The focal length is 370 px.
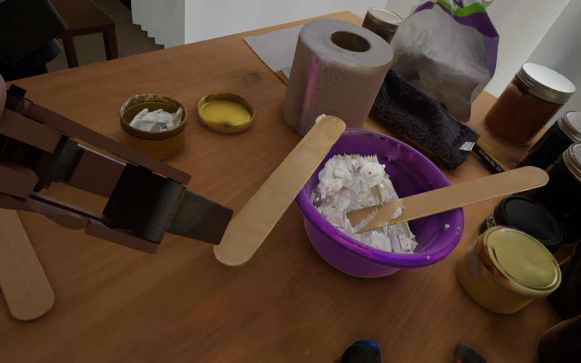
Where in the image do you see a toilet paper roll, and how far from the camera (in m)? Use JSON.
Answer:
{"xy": [357, 56], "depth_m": 0.386}

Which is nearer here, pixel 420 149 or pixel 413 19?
pixel 420 149

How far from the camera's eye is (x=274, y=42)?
0.598 m

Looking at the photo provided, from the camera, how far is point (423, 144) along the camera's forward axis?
470mm

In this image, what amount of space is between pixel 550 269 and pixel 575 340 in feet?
0.199

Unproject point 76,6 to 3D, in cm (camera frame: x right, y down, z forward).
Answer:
(-63.1, -51.7, 109.4)

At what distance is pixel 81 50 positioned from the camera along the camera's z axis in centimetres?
173.4

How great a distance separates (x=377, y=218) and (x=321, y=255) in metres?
0.061

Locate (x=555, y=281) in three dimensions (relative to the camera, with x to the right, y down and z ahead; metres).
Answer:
(0.223, 0.084, 0.312)

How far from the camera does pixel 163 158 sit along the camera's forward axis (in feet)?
1.228

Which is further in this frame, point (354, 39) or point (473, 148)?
point (473, 148)

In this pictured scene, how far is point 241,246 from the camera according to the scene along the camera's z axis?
248 mm

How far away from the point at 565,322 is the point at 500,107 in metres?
0.333

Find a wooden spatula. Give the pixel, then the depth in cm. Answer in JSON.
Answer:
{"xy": [326, 130], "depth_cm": 35.9}

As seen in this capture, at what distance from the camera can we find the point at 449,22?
0.507 meters

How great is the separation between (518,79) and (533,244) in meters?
0.278

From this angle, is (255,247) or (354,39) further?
(354,39)

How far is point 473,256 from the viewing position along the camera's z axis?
13.19 inches

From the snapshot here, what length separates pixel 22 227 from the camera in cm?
29.1
